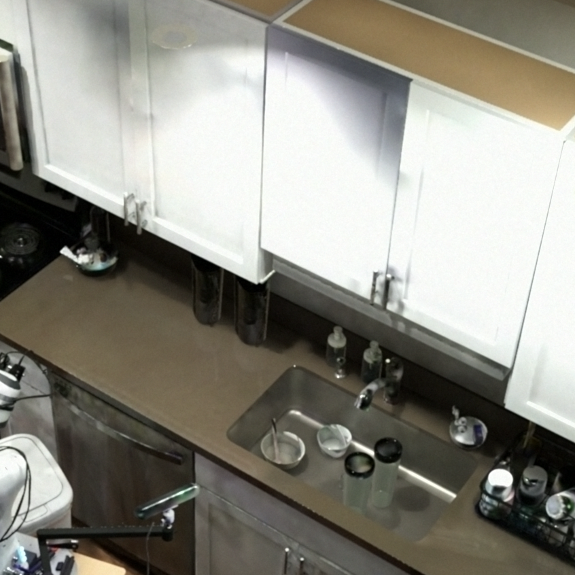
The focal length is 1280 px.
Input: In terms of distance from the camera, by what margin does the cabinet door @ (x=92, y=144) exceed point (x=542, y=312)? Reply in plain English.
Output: The gap is 0.74 meters.
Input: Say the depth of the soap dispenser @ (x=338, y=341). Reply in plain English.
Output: It's 4.27 meters away.
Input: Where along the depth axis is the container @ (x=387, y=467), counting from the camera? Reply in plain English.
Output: It's roughly 4.03 meters from the lens.
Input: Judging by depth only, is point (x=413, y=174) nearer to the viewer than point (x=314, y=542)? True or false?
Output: True
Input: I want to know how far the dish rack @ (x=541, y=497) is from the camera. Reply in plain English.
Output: Roughly 3.90 meters.
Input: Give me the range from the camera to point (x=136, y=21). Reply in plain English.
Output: It's about 3.63 meters away.
